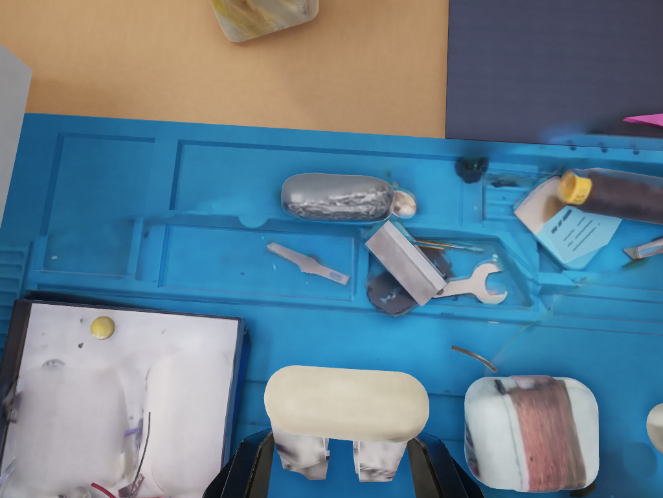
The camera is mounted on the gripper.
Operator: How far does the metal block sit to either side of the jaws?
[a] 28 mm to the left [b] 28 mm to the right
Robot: [b] 28 mm to the right
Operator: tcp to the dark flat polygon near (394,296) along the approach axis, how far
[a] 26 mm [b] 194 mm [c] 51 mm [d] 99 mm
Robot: [a] 26 mm
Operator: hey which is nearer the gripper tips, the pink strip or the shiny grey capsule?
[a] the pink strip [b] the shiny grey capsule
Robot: [b] the shiny grey capsule
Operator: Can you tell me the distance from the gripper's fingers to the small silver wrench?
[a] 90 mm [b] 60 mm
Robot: [a] 90 mm
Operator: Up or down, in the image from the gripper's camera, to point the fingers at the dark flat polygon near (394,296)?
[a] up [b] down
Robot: [a] up
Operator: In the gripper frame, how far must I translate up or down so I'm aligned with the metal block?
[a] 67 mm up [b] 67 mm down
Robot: [a] 67 mm up
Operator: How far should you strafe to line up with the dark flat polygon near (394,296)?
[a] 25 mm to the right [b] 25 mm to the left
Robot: [a] 25 mm to the right
